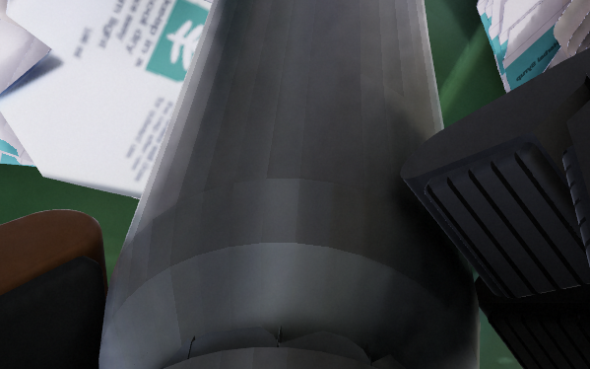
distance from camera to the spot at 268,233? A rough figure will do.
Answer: Roughly 4 inches
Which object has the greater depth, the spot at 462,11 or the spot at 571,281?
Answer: The spot at 462,11
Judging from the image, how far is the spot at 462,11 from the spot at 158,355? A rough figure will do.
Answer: Roughly 16 inches
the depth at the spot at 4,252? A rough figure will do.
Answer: Roughly 5 inches
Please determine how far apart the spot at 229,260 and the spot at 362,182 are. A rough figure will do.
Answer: Roughly 1 inch
